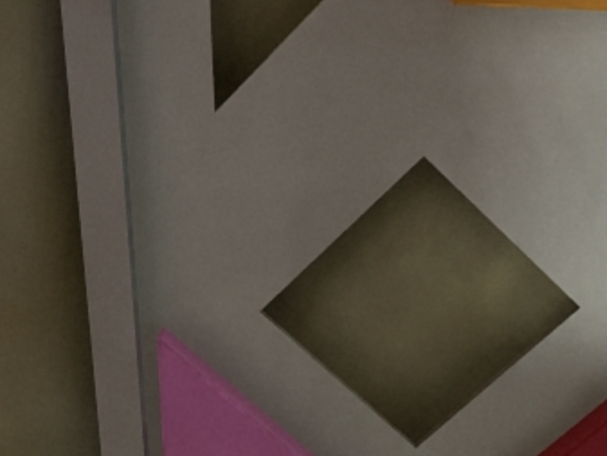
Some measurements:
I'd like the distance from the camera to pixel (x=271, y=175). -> approximately 92 millimetres
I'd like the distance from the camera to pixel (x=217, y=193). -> approximately 92 millimetres
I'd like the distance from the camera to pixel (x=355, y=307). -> approximately 101 millimetres
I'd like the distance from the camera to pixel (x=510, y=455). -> approximately 104 millimetres
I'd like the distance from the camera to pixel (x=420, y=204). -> approximately 97 millimetres
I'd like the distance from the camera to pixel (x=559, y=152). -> approximately 92 millimetres
